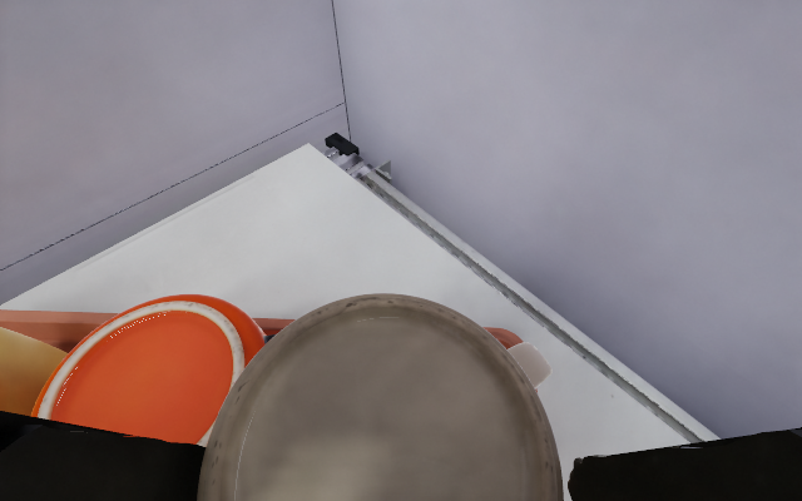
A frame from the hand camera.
Give the straight-line distance between the surface at (618, 301) and the tool tip. 25.7 cm
how to center the jaws on the surface at (21, 192)? left or right, up or down, how much left 27.9 cm, then up 7.5 cm
How far in front of the tool tip does the surface at (21, 192) sit along the gripper's axis, ignoring sideways offset? 18.0 cm
Relative to my fingertips, how far to the side is the surface at (721, 338)? right 21.6 cm
